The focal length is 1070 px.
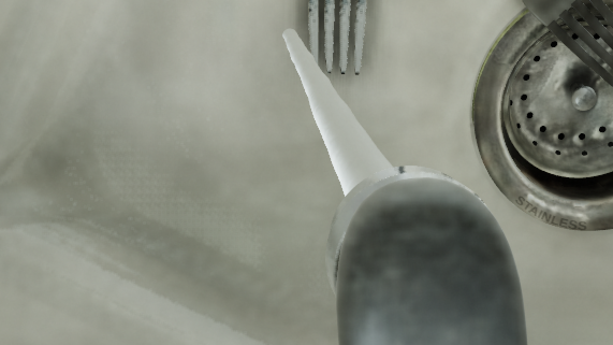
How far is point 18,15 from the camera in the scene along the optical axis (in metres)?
0.435

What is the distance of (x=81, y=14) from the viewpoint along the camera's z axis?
18.05 inches

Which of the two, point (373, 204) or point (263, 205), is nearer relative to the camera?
point (373, 204)

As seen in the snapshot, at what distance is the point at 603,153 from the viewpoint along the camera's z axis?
0.535m

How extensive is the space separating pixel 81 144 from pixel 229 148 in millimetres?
66

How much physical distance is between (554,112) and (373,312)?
412mm

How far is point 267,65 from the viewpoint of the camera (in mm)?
478

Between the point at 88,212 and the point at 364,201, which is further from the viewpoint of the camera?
the point at 88,212

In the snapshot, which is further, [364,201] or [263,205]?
[263,205]

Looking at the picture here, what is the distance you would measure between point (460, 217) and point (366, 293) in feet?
0.052

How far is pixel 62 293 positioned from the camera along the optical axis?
46.0 centimetres

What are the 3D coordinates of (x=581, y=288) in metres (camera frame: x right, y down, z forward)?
(0.128, 0.054, 0.506)

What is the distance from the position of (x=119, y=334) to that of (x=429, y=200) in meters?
0.334

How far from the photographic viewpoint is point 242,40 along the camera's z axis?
47.5 cm

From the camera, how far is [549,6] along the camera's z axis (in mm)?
484

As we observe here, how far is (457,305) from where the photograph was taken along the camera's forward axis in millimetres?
140

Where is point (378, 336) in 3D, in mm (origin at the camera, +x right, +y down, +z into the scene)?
(9, 22, 141)
